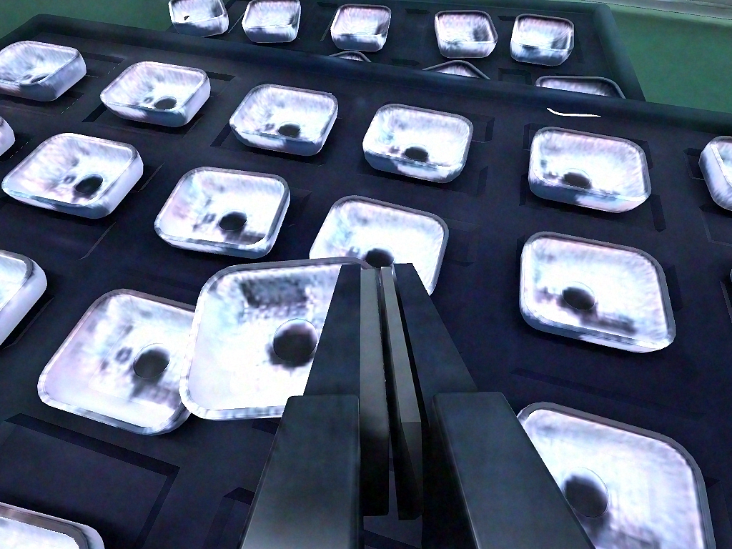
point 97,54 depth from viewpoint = 19.9 centimeters
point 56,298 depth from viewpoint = 11.8 centimeters
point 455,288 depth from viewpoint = 12.0 centimeters
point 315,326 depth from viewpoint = 8.5 centimeters
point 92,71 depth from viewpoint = 19.3 centimeters
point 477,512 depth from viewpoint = 2.3 centimeters
